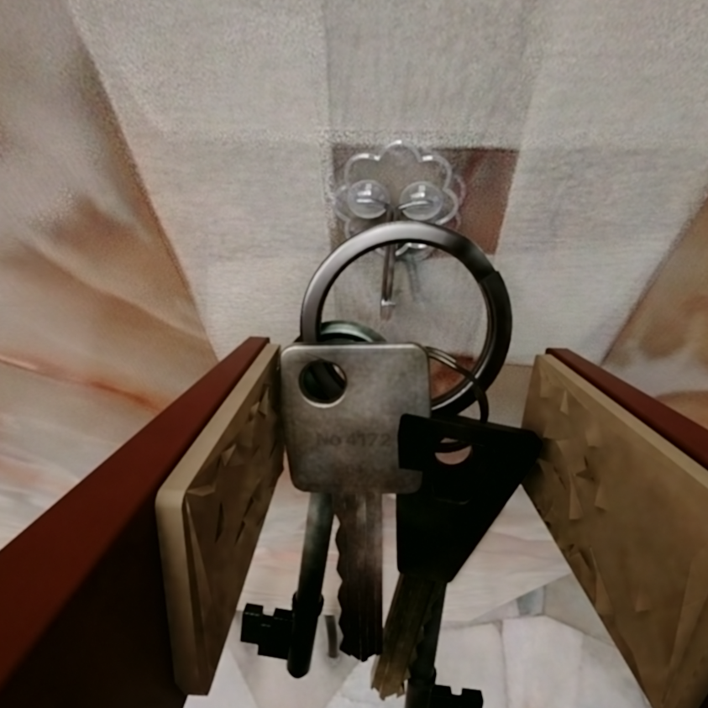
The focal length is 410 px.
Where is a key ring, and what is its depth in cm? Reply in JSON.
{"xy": [399, 443], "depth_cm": 6.1}
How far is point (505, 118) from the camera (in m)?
0.066
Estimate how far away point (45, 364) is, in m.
0.126
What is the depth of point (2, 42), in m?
0.061
